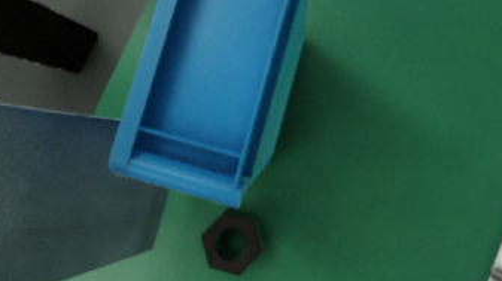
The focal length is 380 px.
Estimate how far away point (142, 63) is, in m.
0.28
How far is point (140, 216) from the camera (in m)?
0.54
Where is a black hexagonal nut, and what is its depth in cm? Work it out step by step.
Pixel: (227, 219)
Opposite edges: (209, 267), (256, 216)
Size in the image = √((256 − 209)² + (267 − 216)²) = 69 px
Physical size ≈ 10.4 cm
Distance from the camera = focal length × physical size / size in the image = 380 × 10.4 / 69 = 57.3 cm
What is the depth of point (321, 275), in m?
0.63
